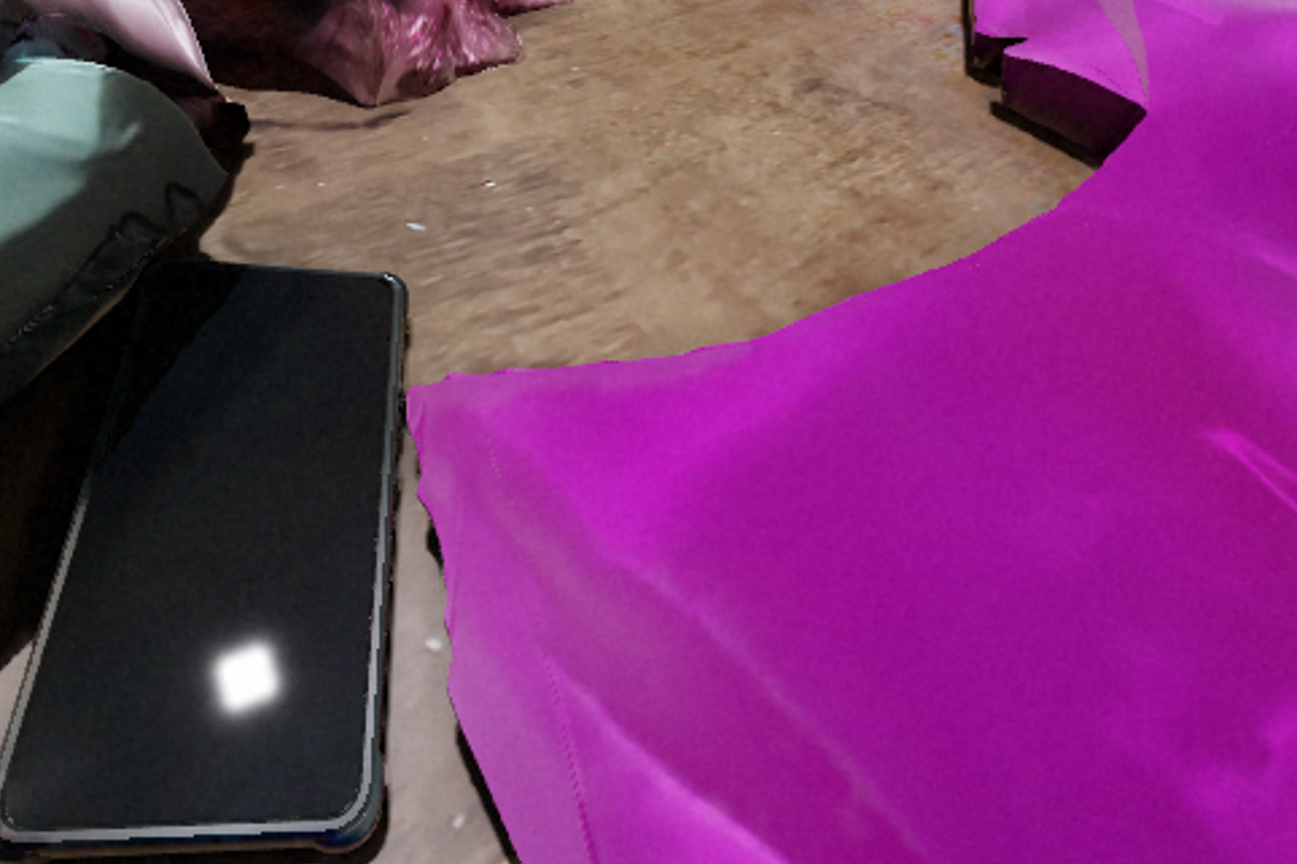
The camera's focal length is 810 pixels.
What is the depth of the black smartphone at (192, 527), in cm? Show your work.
True span ≈ 16.1 cm
Edges: (176, 853), (206, 261)
Span in the image = √((206 − 176)² + (853 − 261)²) = 593 px
Distance from the camera = focal length × true span / span in the image = 810 × 16.1 / 593 = 22.0 cm
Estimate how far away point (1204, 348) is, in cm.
30.5
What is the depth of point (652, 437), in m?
0.246
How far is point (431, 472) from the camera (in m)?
0.222
